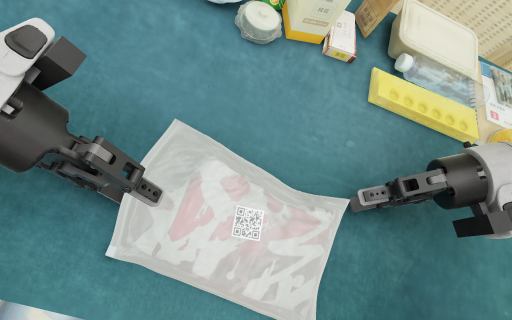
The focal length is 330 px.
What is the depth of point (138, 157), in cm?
44.9
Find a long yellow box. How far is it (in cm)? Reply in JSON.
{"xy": [450, 122], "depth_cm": 63.6}
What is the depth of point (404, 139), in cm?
60.9
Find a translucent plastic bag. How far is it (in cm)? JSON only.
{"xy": [244, 248], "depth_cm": 39.6}
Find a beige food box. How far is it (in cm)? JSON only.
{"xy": [395, 44], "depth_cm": 64.2}
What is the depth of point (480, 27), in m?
1.063
